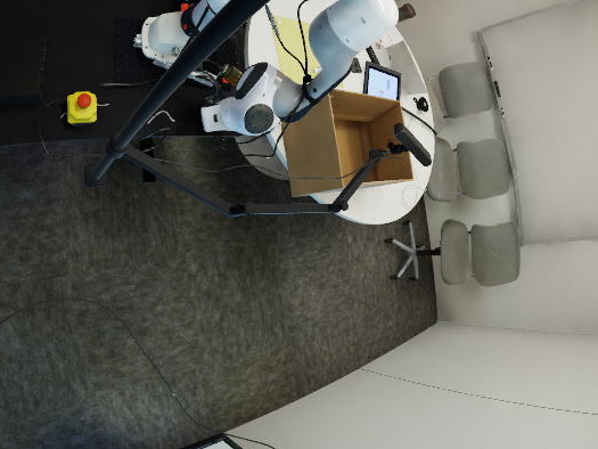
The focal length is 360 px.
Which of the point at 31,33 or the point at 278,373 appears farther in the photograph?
the point at 278,373

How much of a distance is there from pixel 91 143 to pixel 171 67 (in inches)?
58.63

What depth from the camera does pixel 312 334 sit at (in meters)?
2.350

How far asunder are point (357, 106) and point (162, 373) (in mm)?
1578

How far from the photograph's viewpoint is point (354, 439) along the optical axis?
168.2 cm

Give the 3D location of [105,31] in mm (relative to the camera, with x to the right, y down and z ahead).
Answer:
(-551, -564, 845)

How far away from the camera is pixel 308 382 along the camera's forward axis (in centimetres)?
230.0

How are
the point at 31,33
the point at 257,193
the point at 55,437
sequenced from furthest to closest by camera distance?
the point at 257,193 → the point at 55,437 → the point at 31,33

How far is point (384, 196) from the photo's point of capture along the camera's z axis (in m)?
1.755

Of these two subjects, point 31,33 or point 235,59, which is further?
point 235,59

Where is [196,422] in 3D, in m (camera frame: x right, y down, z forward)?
(-0.555, 1.082, 1.735)

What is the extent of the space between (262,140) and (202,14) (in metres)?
1.383

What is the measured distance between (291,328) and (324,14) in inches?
76.57

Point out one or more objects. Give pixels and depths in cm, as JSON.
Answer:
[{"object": "stop button", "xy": [88, 101], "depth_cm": 73.6}, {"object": "chair", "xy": [437, 189], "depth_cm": 247.3}]

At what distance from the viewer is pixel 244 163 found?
6.887 feet

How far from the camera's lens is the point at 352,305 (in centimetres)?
261.4

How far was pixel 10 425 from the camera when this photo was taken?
113.3 centimetres

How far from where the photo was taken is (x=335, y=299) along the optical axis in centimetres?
250.4
